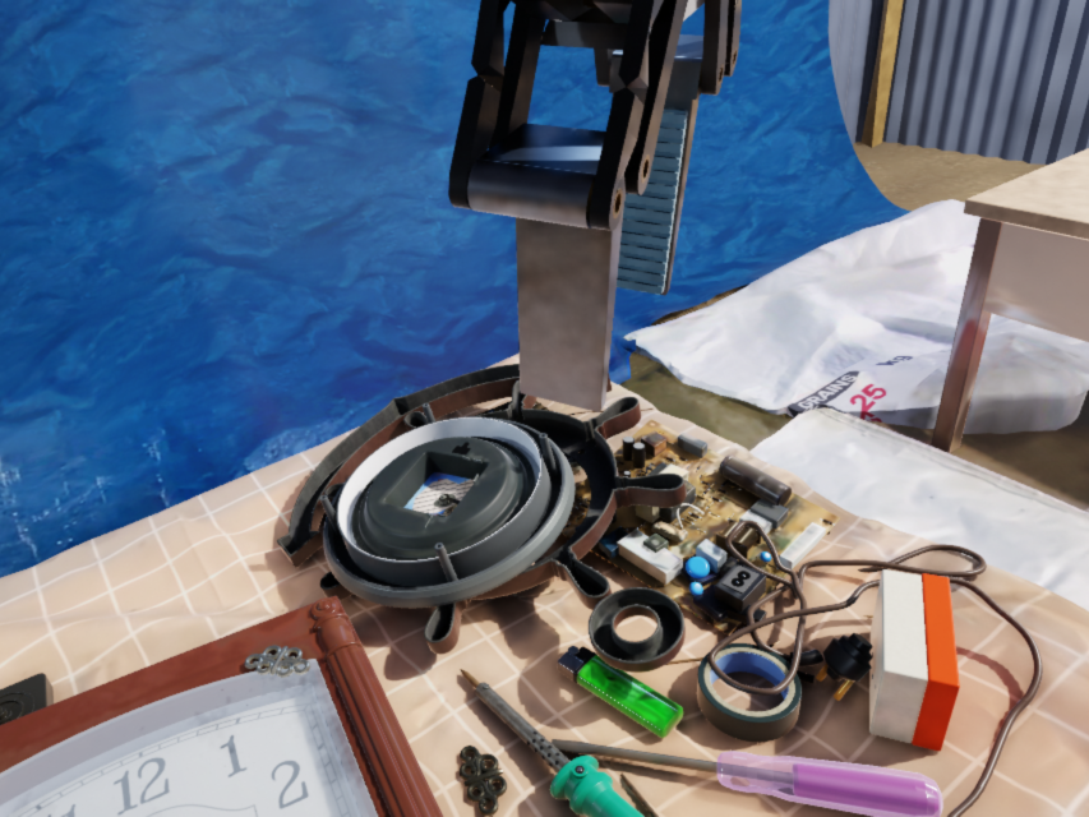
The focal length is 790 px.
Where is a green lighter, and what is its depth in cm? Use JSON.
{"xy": [618, 696], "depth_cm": 48.0}
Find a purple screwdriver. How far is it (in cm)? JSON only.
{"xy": [872, 784], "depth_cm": 40.1}
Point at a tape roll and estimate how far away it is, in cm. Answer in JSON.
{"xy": [787, 718], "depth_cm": 44.7}
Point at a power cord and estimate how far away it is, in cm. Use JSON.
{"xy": [850, 656], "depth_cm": 45.7}
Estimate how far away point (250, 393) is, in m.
1.517
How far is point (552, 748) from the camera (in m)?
0.452
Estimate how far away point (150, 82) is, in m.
1.564
